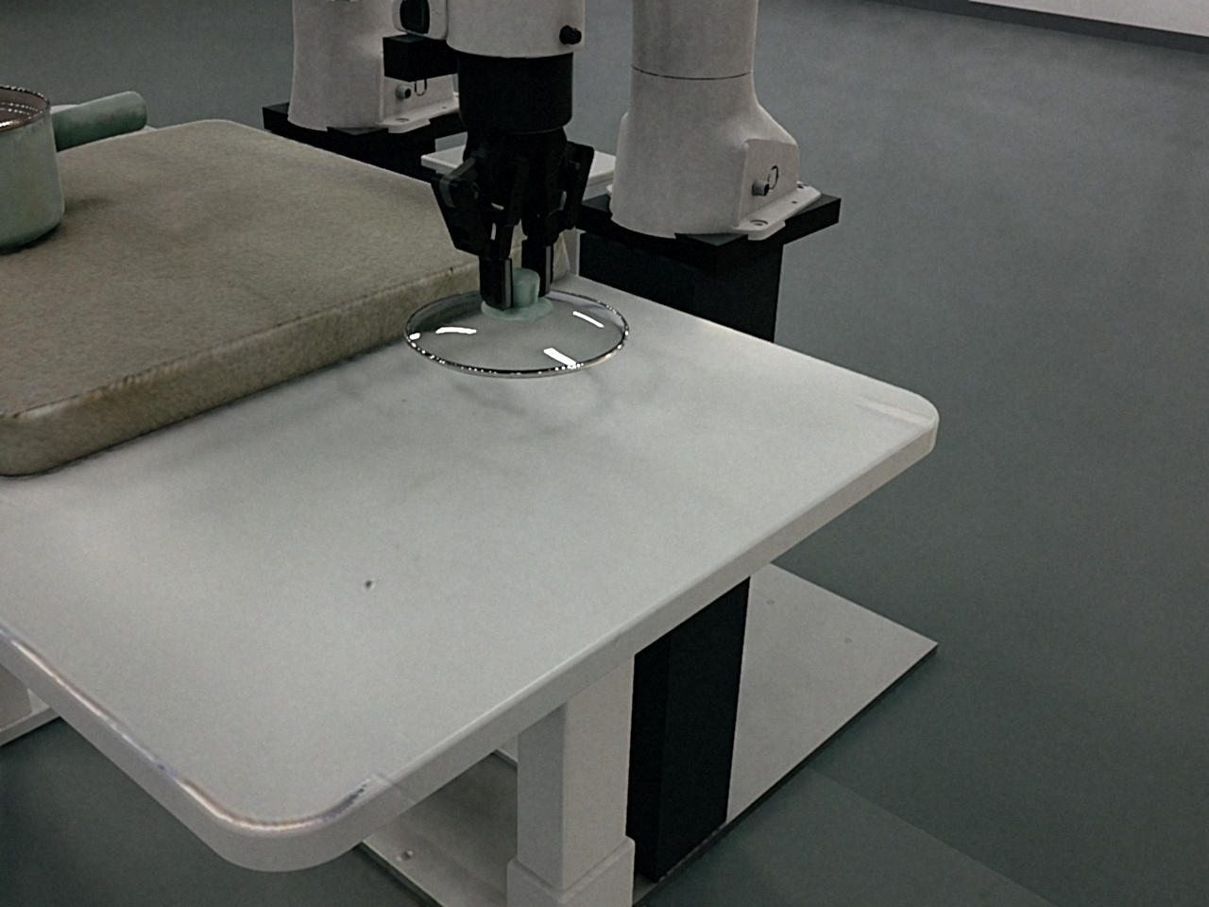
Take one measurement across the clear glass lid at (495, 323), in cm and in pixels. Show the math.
True size ≈ 15.7 cm
Opposite edges: (405, 323), (626, 323)
Size in pixels = 626 - 405 = 221 px
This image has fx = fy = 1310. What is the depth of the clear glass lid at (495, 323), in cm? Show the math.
Distance = focal length * true size / size in pixels = 1310 * 15.7 / 221 = 93.1 cm
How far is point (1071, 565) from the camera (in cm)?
221.0
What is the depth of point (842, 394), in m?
0.956
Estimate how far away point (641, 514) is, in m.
0.798
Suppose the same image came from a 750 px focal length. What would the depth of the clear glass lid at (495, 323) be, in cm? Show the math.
Distance = focal length * true size / size in pixels = 750 * 15.7 / 221 = 53.3 cm
